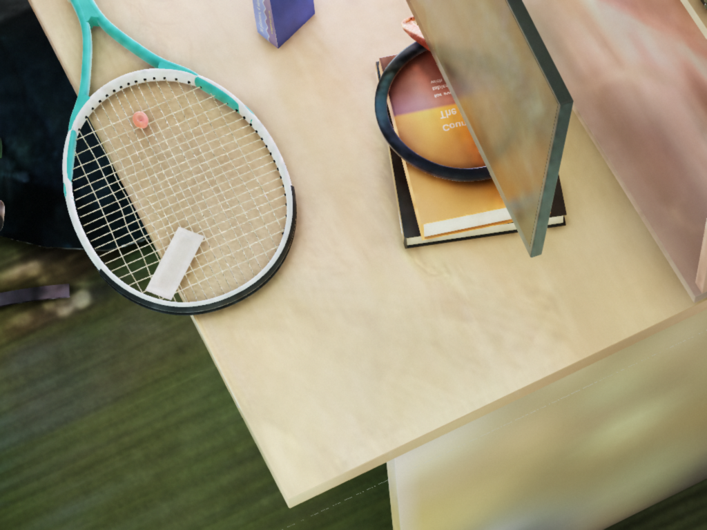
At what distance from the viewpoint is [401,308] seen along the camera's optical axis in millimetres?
2915

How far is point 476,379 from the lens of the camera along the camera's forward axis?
9.409 feet

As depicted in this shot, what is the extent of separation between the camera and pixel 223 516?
3.62 meters

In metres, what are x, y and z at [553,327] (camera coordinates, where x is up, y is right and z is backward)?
(-0.076, 0.243, -2.894)

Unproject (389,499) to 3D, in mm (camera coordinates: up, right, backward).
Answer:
(-357, 54, -3620)

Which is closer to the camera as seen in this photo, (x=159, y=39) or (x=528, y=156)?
(x=528, y=156)

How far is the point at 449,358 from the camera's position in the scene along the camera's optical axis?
9.455 feet

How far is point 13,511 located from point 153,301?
2.790 feet

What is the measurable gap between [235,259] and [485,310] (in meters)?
0.32

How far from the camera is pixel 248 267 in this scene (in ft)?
9.68

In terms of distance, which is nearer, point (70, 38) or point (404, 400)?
point (404, 400)

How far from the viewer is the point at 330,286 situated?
293.4cm

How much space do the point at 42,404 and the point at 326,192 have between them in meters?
0.91

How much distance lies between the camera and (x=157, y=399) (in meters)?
3.71

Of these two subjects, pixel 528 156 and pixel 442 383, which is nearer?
pixel 528 156

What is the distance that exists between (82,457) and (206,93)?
831 mm

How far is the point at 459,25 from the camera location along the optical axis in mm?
2737
